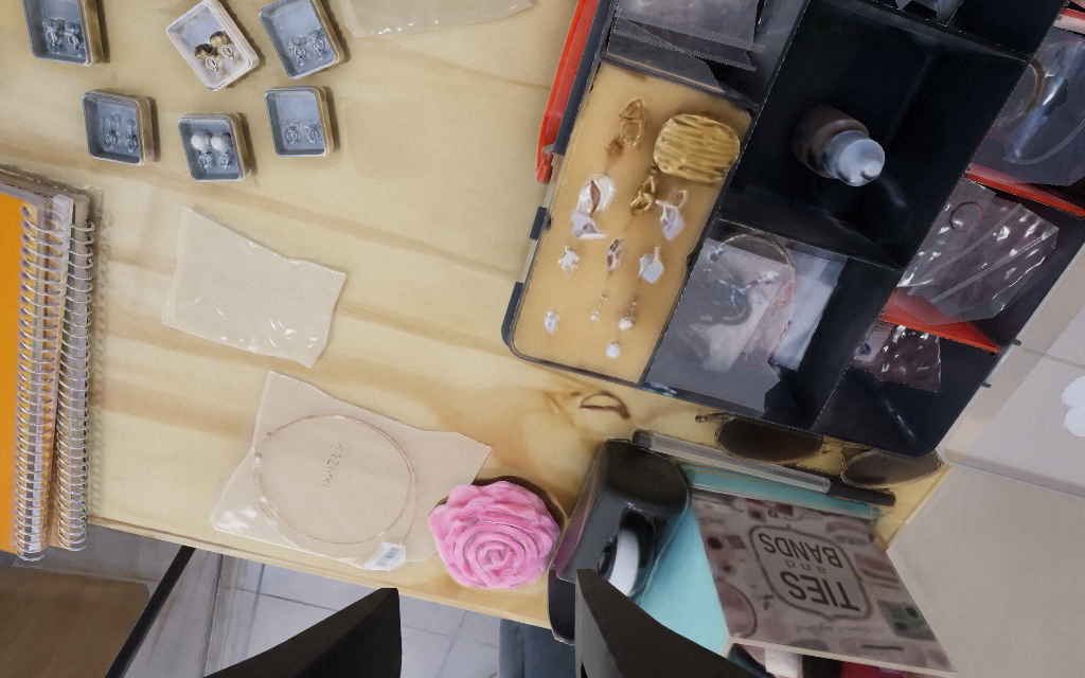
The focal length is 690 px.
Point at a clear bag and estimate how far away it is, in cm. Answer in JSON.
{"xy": [296, 477], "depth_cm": 34.4}
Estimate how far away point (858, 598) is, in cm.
30.2
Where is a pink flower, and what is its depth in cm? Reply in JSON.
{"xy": [465, 528], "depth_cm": 34.6}
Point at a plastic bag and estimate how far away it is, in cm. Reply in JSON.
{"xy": [217, 271], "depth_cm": 29.1}
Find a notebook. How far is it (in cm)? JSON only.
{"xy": [68, 480], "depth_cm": 33.6}
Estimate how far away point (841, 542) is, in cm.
33.2
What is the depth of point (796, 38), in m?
0.249
